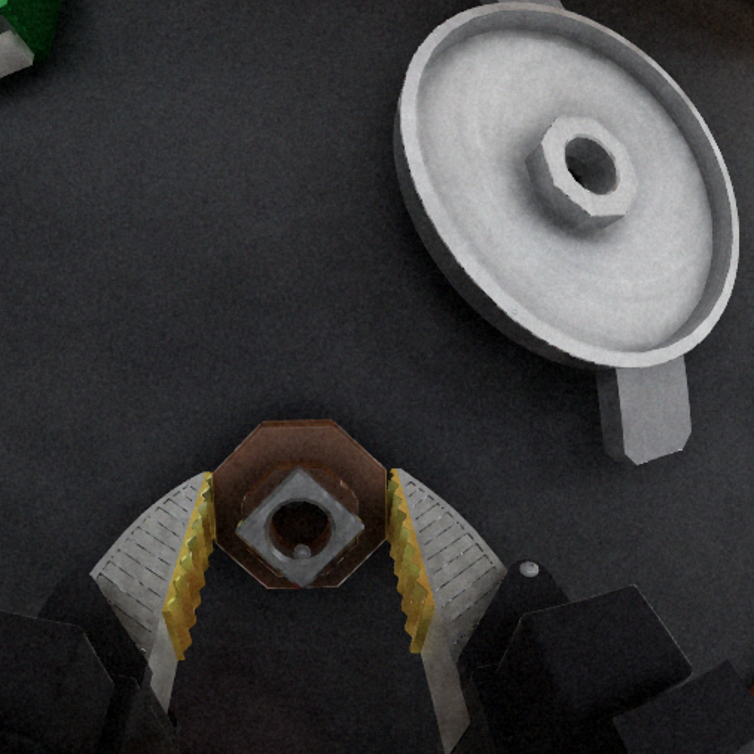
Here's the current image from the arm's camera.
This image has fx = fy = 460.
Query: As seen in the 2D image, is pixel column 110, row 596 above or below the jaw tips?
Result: Pixel column 110, row 596 appears below the jaw tips in the 2D image.
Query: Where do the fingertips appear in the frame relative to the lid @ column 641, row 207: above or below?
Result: In the frame, the fingertips are below the lid @ column 641, row 207.
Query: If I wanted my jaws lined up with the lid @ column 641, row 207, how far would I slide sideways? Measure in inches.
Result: 4.3 inches right.
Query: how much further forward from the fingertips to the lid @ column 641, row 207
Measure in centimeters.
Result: The lid @ column 641, row 207: 3.1 centimeters.
